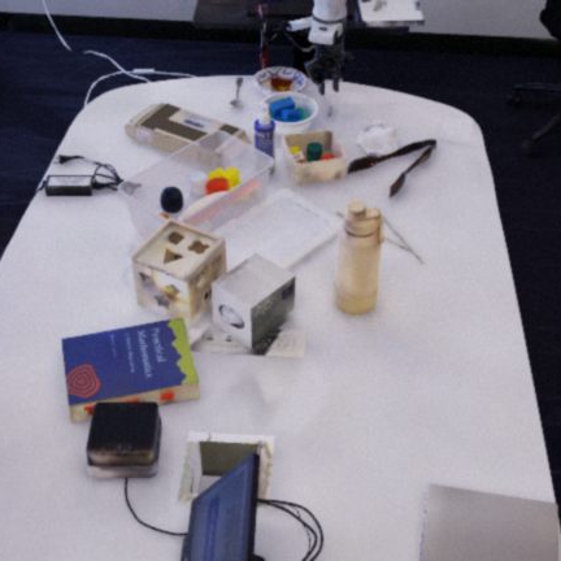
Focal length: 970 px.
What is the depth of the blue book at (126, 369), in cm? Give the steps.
True span ≈ 24.0 cm
Edge pixels: (66, 381), (192, 358)
Apparent span = √((192 − 66)² + (381 − 358)²) = 128 px
Depth = focal length × true span / apparent span = 970 × 24.0 / 128 = 181.9 cm
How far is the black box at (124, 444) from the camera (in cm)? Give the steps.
True span ≈ 13.5 cm
Edge pixels: (124, 402), (124, 477)
Apparent span = 477 − 402 = 75 px
Depth = focal length × true span / apparent span = 970 × 13.5 / 75 = 174.6 cm
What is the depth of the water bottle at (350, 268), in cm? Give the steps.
True span ≈ 9.0 cm
Edge pixels: (335, 267), (378, 271)
Apparent span = √((378 − 335)² + (271 − 267)²) = 43 px
Depth = focal length × true span / apparent span = 970 × 9.0 / 43 = 203.0 cm
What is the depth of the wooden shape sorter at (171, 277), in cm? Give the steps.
True span ≈ 19.7 cm
Edge pixels: (157, 312), (194, 226)
Apparent span = √((194 − 157)² + (312 − 226)²) = 94 px
Depth = focal length × true span / apparent span = 970 × 19.7 / 94 = 203.3 cm
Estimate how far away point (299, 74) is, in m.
2.72
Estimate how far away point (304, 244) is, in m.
2.21
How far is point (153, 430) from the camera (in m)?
1.73
